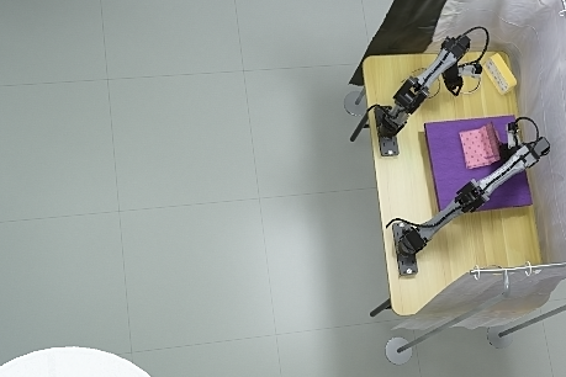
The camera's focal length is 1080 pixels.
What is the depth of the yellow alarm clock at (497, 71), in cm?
446.2
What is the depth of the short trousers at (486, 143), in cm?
409.8
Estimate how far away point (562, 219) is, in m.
3.741
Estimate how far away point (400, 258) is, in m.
3.986
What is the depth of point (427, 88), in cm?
371.2
